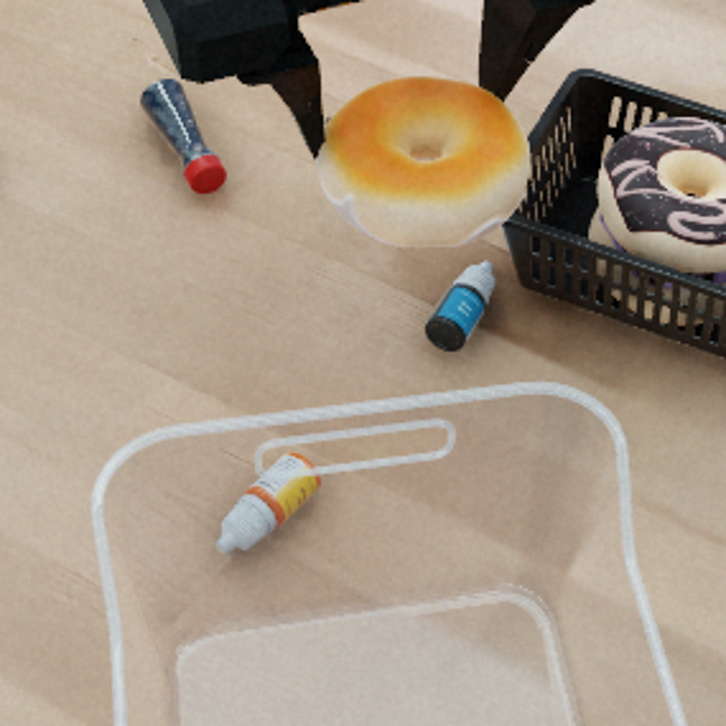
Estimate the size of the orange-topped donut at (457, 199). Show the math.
Actual size: about 8.4 cm
Opposite edges: (316, 161), (529, 161)
Apparent size = 529 - 316 = 213 px
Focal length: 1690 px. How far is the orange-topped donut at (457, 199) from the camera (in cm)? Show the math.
Distance from the camera = focal length * actual size / apparent size = 1690 * 8.4 / 213 = 66.6 cm
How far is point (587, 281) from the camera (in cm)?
76.0
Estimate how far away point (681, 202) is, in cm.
70.7
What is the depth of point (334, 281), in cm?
75.0
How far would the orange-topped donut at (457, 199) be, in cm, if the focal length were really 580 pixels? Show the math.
Distance from the camera = focal length * actual size / apparent size = 580 * 8.4 / 213 = 22.9 cm
